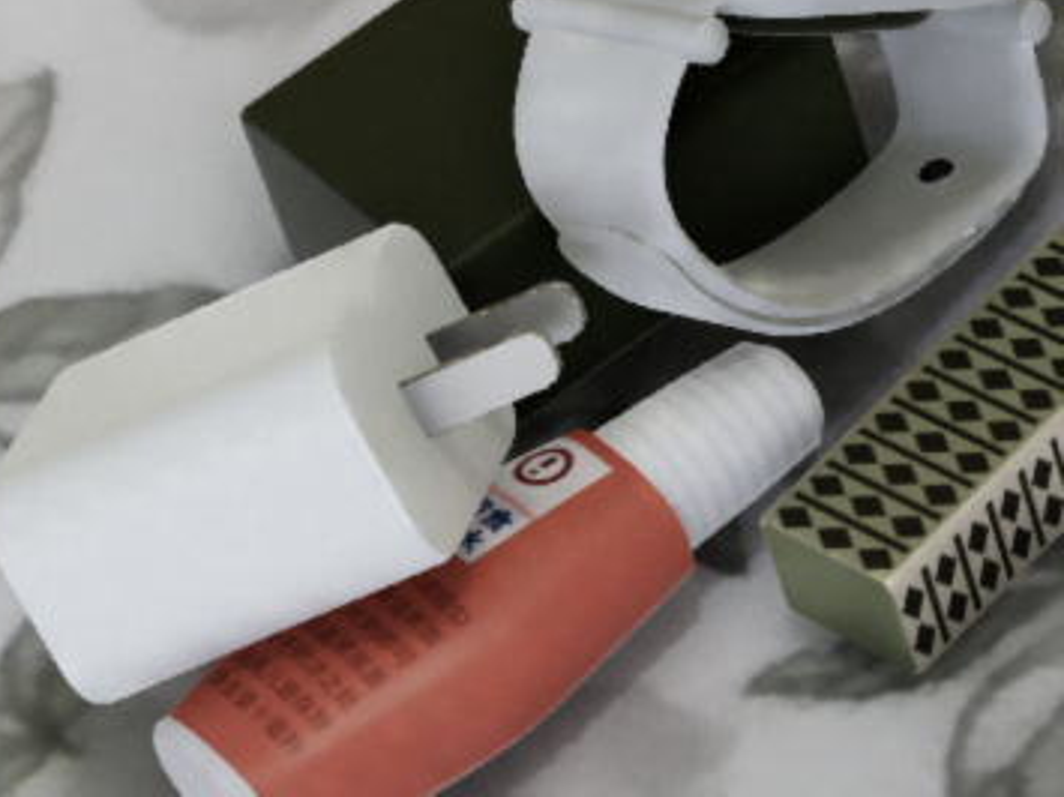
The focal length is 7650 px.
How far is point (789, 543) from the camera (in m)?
0.767
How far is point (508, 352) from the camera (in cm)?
76.4
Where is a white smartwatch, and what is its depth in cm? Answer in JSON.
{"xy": [591, 100], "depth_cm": 77.8}
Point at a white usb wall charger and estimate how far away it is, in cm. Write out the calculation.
Location: (325, 408)
Endpoints: (6, 576), (587, 316)
Size in the image = √((587 - 6)² + (576 - 316)²) = 637 px
Physical size ≈ 6.4 cm
Depth = focal length · physical size / size in the image = 7650 · 6.4 / 637 = 76.9 cm
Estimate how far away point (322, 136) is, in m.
0.814
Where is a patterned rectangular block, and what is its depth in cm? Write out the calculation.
Location: (846, 561)
Endpoints: (896, 385), (1053, 542)
Size in the image = √((1053 - 896)² + (542 - 385)²) = 222 px
Physical size ≈ 2.2 cm
Depth = focal length · physical size / size in the image = 7650 · 2.2 / 222 = 75.8 cm
